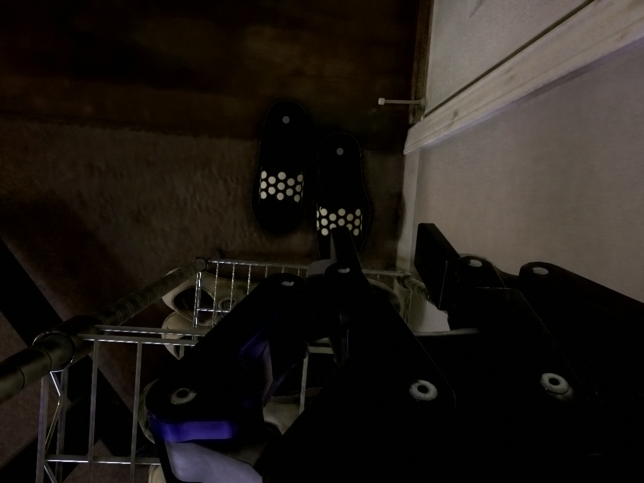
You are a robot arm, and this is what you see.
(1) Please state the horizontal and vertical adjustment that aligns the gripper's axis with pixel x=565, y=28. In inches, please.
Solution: Right by 8.9 inches, up by 4.4 inches
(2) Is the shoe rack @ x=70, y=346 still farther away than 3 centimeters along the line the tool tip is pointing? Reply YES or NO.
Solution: YES
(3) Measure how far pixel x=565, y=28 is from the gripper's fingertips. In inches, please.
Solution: 14.1 inches
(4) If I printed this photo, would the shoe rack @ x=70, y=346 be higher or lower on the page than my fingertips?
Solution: Lower
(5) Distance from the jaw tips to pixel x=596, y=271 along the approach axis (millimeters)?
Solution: 121 millimeters
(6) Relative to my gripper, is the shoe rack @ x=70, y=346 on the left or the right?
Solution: Left
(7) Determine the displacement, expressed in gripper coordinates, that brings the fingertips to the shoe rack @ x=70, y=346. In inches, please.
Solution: Left by 7.8 inches, down by 4.0 inches, forward by 2.8 inches
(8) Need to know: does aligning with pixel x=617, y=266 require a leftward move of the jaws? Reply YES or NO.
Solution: NO
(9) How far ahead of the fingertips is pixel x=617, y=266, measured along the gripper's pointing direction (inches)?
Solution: 4.1 inches
